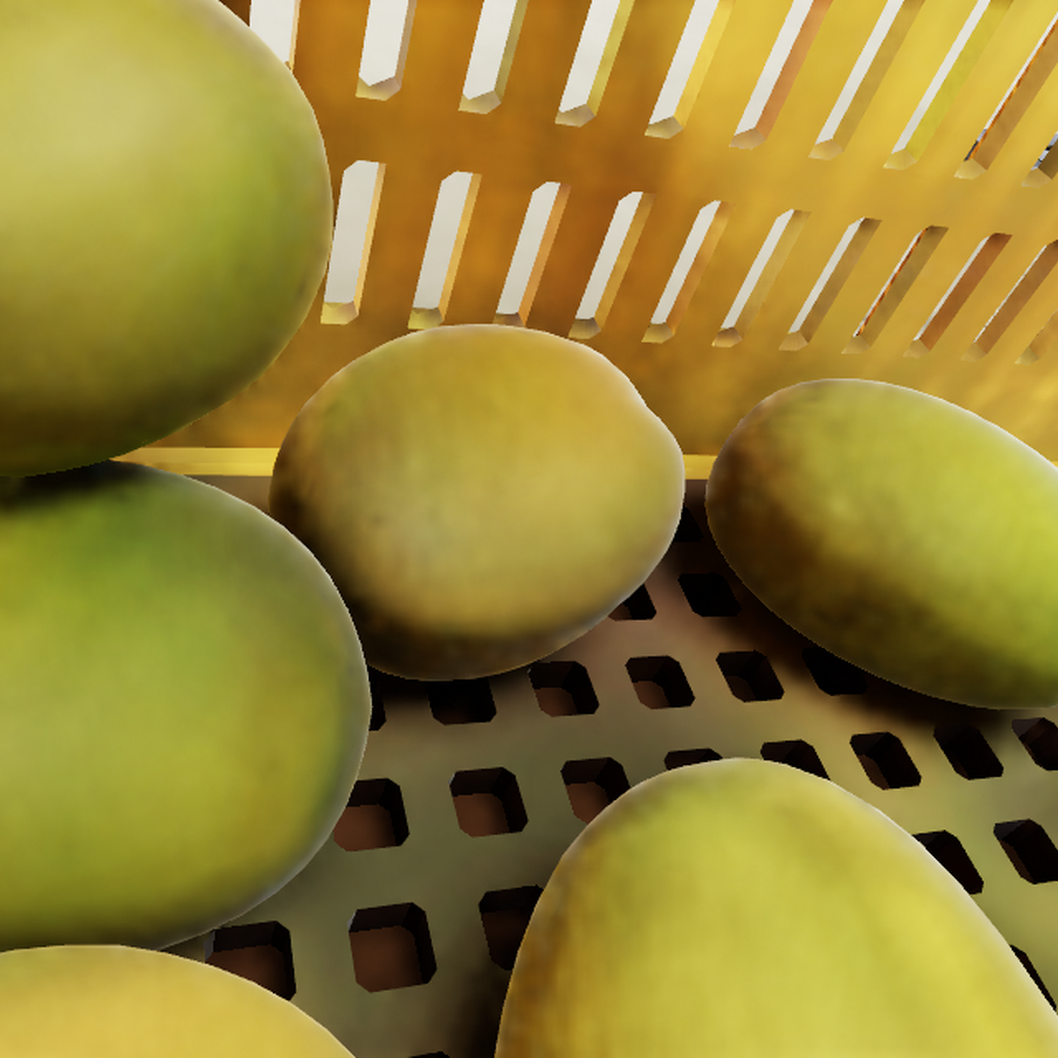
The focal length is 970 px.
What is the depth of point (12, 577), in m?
0.094
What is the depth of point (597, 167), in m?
0.156
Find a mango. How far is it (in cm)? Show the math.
Location: (941, 544)
Opposite edges: (869, 672), (993, 424)
Size in the image = sqrt((993 - 869)^2 + (672 - 424)^2) = 277 px
Real size: about 4.8 cm
Depth = focal length * real size / size in the image = 970 * 4.8 / 277 = 16.8 cm
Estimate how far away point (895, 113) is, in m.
0.161
